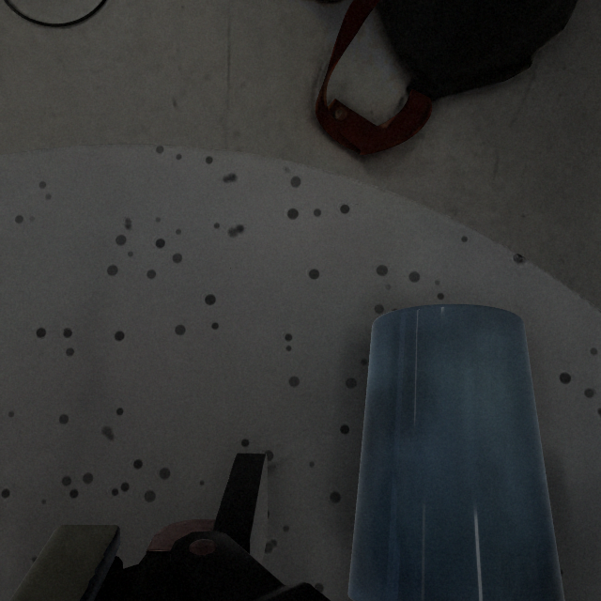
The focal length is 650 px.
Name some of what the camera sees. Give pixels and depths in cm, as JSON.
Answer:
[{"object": "light blue cup", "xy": [439, 365], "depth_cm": 14.6}]

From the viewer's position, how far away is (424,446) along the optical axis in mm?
141

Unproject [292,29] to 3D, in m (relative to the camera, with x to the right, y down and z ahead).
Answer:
(-0.010, -0.351, 0.843)

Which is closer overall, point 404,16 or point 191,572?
point 191,572

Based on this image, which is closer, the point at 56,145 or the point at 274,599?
the point at 274,599

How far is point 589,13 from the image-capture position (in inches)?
32.77

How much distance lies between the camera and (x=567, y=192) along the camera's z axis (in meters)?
0.785

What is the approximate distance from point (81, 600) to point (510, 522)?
86mm

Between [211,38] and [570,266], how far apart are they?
1.747 ft

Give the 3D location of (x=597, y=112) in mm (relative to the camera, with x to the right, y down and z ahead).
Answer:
(367, -233, 805)

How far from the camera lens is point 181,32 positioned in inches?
33.36

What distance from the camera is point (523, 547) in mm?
134

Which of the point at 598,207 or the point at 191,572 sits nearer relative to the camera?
the point at 191,572

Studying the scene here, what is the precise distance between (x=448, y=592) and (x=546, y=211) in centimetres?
72.3

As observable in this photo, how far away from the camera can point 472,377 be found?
0.471 feet

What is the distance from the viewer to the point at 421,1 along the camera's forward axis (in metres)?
0.715

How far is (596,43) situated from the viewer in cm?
82.4

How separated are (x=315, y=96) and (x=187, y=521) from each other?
2.491 feet
